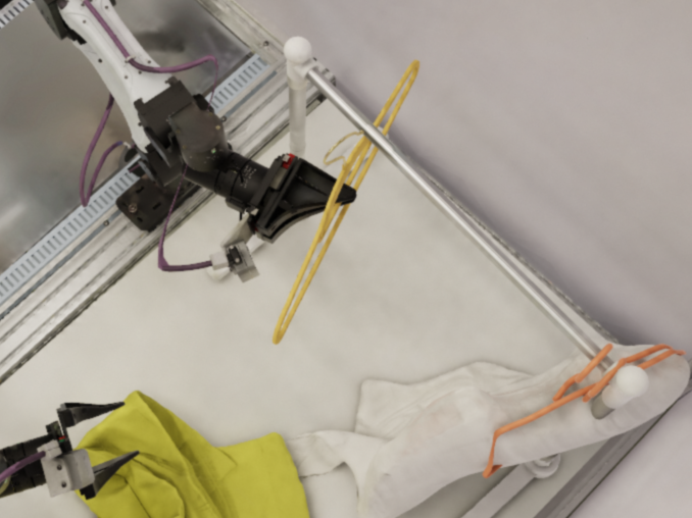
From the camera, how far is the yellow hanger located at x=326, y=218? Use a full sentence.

The camera sees the yellow hanger located at x=326, y=218 at a depth of 124 centimeters.

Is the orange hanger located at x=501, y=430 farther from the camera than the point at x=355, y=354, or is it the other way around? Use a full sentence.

When the orange hanger located at x=501, y=430 and the point at x=355, y=354 are compared by camera distance, the farther is the point at x=355, y=354.

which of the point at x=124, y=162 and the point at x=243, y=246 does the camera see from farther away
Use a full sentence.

Between the point at x=124, y=162 and the point at x=243, y=246, the greater distance from the camera belongs to the point at x=124, y=162.

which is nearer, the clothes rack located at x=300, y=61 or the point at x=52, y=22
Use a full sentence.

Of the clothes rack located at x=300, y=61 and the point at x=52, y=22, the one in front from the camera's view is the clothes rack located at x=300, y=61.

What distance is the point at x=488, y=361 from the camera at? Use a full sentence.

The distance from the camera to the point at x=488, y=361 is 159 centimeters.

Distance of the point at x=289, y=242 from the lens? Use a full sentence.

Measured from the camera, the point at x=289, y=242 is 166 centimeters away.

